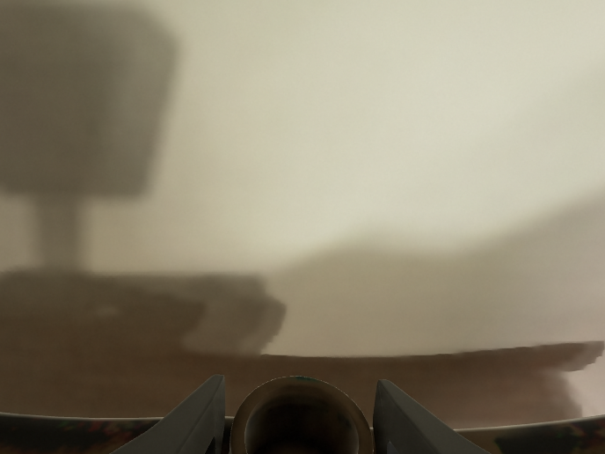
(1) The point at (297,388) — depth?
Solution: 114 mm
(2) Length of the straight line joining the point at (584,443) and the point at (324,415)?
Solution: 79 mm
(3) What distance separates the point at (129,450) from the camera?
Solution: 64 mm
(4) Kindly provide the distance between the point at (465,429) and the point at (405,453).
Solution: 65 mm
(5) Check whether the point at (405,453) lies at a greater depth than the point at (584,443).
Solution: no
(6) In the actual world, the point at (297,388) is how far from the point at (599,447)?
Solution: 91 mm
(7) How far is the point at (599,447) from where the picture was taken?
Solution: 126 mm
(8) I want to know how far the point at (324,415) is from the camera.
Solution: 116 mm
